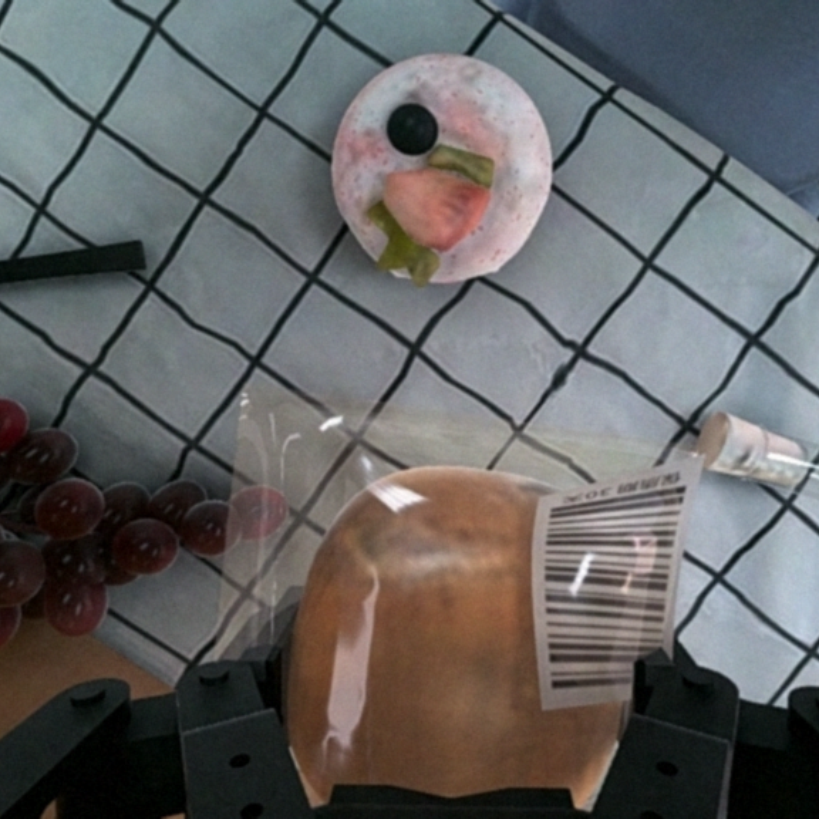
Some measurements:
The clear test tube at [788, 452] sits 13.5 cm from the gripper's fingertips.
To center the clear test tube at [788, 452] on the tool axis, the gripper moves 11.3 cm to the right and 3.0 cm up.
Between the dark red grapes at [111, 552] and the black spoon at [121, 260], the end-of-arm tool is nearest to the dark red grapes.
